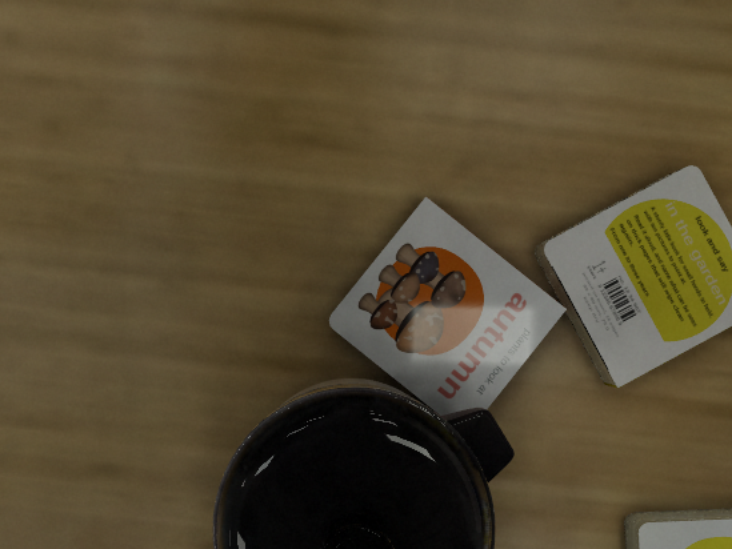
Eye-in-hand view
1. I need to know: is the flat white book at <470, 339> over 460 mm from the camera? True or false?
False.
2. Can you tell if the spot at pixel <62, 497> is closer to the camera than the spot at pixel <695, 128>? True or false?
True.
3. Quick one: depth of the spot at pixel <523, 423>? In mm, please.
268 mm, roughly.
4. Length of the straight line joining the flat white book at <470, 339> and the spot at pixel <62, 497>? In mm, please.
My estimate is 250 mm.
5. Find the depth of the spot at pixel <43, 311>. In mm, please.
It's roughly 256 mm from the lens.
